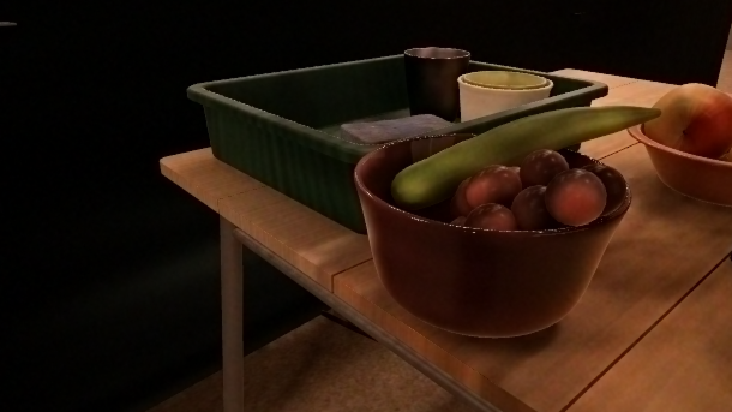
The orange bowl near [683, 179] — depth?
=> 438 millimeters
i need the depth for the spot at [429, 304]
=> 261 millimeters
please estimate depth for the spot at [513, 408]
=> 249 millimeters
